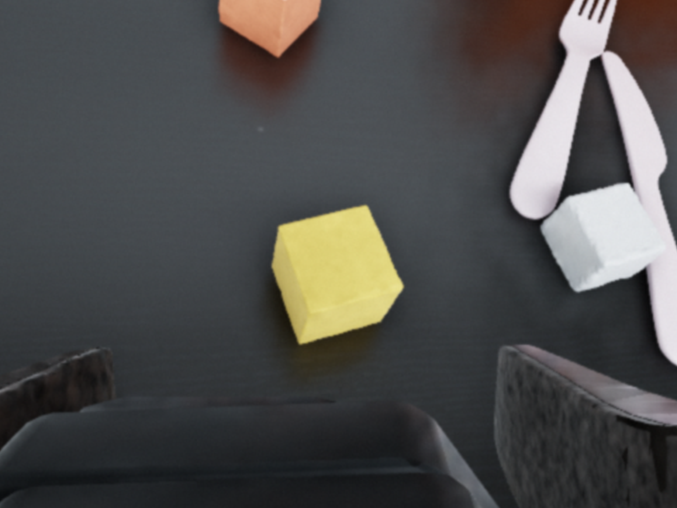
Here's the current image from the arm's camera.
Input: I'm checking: the white pink fork at pixel <542, 173> further than 0.18 meters from the camera? Yes or no?
Output: yes
Input: I want to know how far the spot at <221, 148> is from the yellow cube at pixel <311, 256>. Use meters. Round it. Digits only.
Output: 0.08
Input: From this vantage point, how far off is the spot at <580, 224> (meters)? Round it. Digits only.
Output: 0.26
Input: Camera distance of the pale pink knife at pixel <673, 334> (meters)? Round it. Digits only.
Output: 0.26
Input: Distance, the white block at pixel <597, 235> to the pale pink knife at pixel <673, 334> (meters)? Round it. Digits only.
Output: 0.05
Input: Which is the more distant of the yellow cube at pixel <311, 256> and the spot at <221, 148>?
Output: spot at <221, 148>
